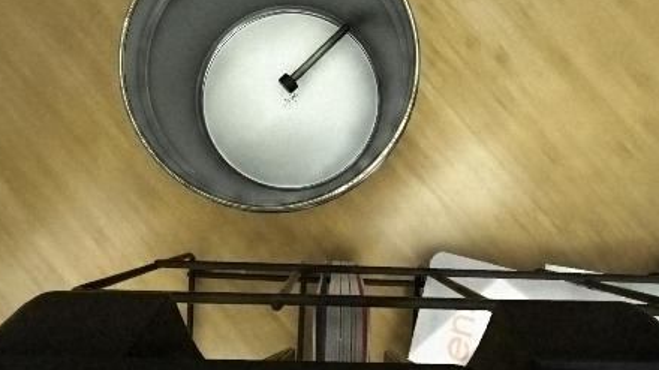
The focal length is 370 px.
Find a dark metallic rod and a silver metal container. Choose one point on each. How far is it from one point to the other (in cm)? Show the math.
Dark metallic rod: pixel (288, 81), depth ~ 19.0 cm
Silver metal container: pixel (226, 48), depth ~ 20.1 cm
Difference across the image ~ 4.0 cm
Depth difference = 20.1 - 19.0 = 1.1 cm
Distance = sqrt(difference across the image**2 + depth difference**2) = sqrt(4.0**2 + 1.1**2) = 4.1 cm
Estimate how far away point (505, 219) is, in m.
0.222
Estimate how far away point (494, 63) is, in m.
0.225
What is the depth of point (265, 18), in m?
0.201
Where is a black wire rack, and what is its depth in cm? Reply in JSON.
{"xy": [656, 307], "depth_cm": 11.2}
